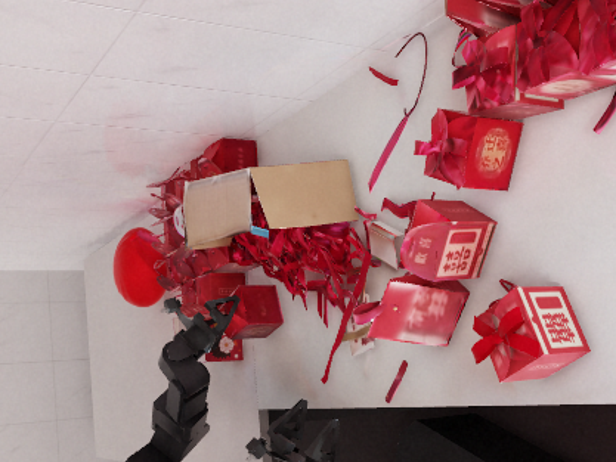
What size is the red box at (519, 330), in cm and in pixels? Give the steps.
Physical size ≈ 14.3 cm
Opposite edges: (471, 351), (571, 308)
Size in pixels = √((571 - 471)² + (351 - 308)²) = 109 px
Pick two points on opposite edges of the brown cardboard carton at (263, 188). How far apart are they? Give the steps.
Physical size ≈ 11.4 cm
Opposite edges: (259, 166), (271, 228)
Size in pixels = √((271 - 259)² + (228 - 166)²) = 63 px
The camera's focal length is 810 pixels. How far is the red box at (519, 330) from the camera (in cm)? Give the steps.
Distance from the camera = focal length × physical size / size in pixels = 810 × 14.3 / 109 = 106.3 cm
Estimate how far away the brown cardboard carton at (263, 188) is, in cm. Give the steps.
Distance from the camera = focal length × physical size / size in pixels = 810 × 11.4 / 63 = 146.6 cm
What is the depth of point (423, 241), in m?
1.158
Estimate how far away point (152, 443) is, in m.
1.887
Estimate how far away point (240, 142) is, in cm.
182.9
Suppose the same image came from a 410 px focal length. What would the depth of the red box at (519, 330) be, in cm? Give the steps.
Distance from the camera = focal length × physical size / size in pixels = 410 × 14.3 / 109 = 53.8 cm
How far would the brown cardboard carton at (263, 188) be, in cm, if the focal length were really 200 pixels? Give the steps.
Distance from the camera = focal length × physical size / size in pixels = 200 × 11.4 / 63 = 36.2 cm
